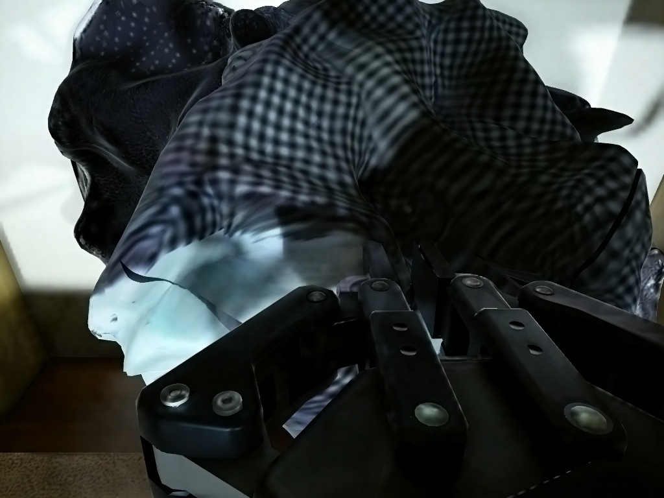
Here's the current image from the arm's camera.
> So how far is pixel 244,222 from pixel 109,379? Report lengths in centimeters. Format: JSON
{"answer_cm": 35.1}
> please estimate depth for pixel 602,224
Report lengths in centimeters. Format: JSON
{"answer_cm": 17.6}
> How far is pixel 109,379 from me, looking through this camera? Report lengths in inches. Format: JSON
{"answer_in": 17.6}
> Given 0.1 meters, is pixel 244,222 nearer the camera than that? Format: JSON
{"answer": false}
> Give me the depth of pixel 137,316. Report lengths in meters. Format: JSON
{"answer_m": 0.180}
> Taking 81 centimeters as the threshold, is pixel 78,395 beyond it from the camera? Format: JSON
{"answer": false}
